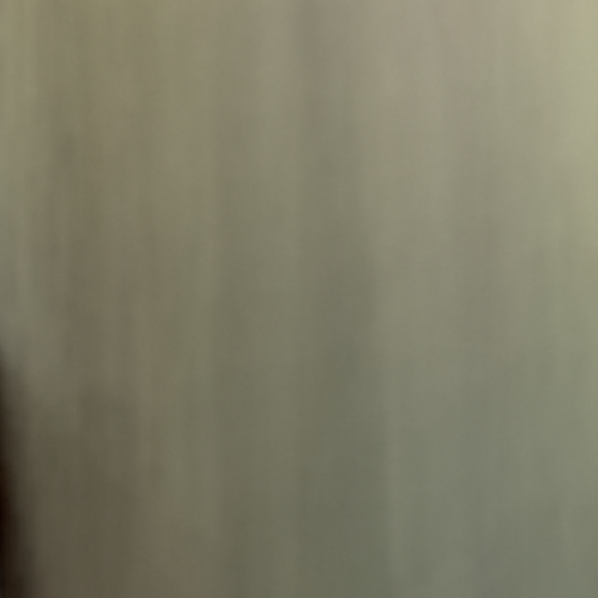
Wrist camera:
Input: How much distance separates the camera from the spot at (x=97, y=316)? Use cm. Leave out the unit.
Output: 4.9
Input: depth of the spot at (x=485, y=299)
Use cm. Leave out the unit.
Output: 4.6
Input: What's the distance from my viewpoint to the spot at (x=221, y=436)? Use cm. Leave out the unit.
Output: 4.7
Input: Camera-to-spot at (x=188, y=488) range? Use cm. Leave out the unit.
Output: 4.7
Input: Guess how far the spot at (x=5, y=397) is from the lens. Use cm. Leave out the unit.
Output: 5.5
